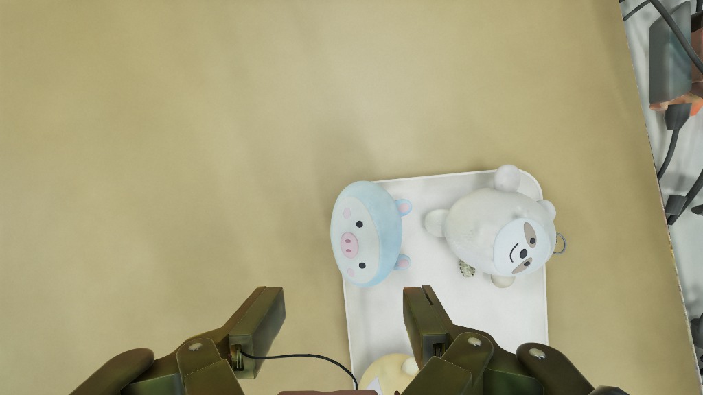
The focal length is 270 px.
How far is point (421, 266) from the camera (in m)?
0.310
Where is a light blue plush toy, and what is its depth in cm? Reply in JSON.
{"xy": [363, 254], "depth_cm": 24.2}
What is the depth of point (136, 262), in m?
0.329
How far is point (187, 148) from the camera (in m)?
0.314
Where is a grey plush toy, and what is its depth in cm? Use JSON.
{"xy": [527, 239], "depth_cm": 22.1}
